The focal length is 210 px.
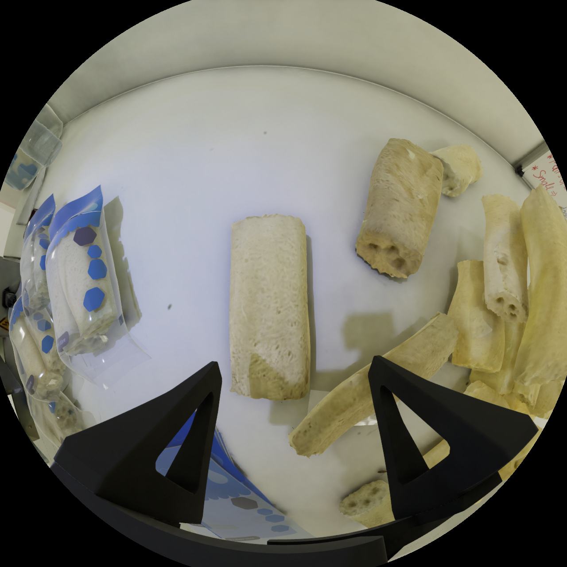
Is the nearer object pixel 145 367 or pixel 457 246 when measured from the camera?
pixel 145 367

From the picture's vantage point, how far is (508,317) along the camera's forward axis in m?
0.102

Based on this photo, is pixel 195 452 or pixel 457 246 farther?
pixel 457 246

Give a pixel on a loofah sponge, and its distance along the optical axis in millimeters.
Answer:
(318,429), 101 millimeters

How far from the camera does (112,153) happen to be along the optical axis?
0.209 meters

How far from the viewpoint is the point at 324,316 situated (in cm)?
18.1

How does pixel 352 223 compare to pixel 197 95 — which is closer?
pixel 352 223

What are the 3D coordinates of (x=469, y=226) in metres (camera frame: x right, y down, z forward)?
(0.262, -0.080, 0.197)

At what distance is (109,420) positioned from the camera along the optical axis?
0.106 ft

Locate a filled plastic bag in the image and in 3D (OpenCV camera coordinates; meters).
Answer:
(93, 343), at (-0.172, 0.055, 0.124)

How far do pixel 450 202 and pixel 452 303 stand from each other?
0.147 meters

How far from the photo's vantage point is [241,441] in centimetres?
16.4

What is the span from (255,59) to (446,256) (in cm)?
47.3

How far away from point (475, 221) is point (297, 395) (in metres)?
0.330

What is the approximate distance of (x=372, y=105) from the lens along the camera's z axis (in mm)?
222

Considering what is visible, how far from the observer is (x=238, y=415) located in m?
0.168

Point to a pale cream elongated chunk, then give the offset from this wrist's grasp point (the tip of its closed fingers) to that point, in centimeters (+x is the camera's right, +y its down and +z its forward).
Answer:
(505,240), offset (18.3, -7.9, 0.8)

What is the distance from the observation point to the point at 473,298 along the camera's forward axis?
0.417 ft

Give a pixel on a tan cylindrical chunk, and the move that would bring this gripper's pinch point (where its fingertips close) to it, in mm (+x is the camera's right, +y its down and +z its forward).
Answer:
(385, 227), offset (73, -85, 51)

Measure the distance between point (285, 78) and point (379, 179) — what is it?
0.288 metres

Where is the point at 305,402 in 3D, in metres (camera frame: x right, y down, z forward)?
(0.021, 0.113, 0.171)
